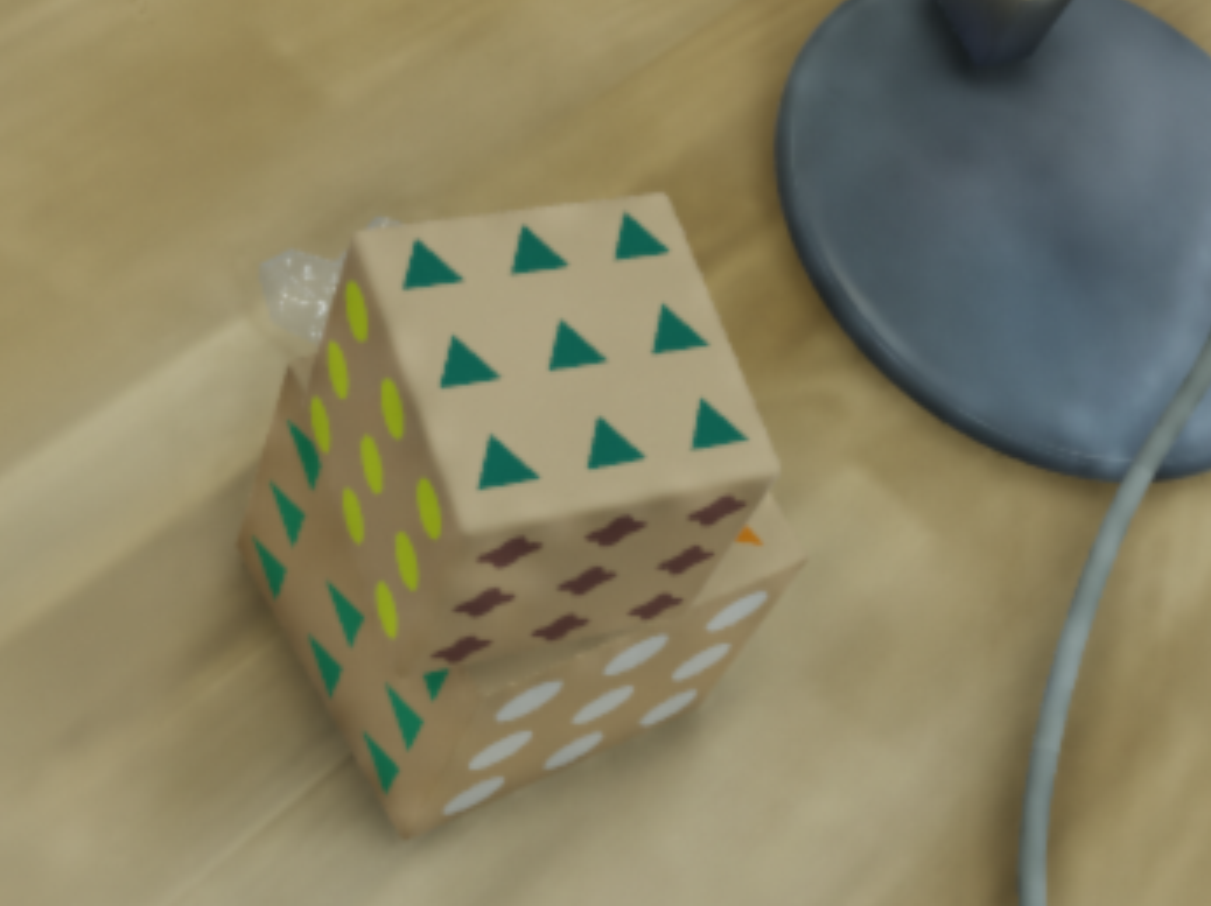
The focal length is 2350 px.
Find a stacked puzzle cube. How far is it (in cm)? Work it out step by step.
Location: (533, 376)
Opposite edges: (490, 213), (585, 636)
Apparent size = sqrt((585 - 490)**2 + (636 - 213)**2) = 434 px
Actual size ~ 7.2 cm
Depth = focal length * actual size / apparent size = 2350 * 7.2 / 434 = 39.0 cm
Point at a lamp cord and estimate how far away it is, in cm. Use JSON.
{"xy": [1072, 631], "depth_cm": 50.7}
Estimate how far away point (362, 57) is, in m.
0.521
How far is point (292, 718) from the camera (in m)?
0.450
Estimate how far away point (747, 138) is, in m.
0.555
